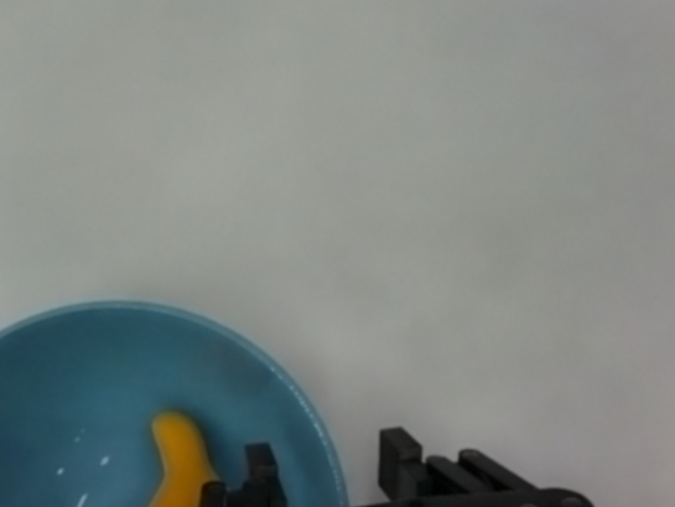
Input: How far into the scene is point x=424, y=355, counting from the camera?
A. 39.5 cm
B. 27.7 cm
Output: B
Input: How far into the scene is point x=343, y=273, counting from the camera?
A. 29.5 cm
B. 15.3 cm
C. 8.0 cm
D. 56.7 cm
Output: A
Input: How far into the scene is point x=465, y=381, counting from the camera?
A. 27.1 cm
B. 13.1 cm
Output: A
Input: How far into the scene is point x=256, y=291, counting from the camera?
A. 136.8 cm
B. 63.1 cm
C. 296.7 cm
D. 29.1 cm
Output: D
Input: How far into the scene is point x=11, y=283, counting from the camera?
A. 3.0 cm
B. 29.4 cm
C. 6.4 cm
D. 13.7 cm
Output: B
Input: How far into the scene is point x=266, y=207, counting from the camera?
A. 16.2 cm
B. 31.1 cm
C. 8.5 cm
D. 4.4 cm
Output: B
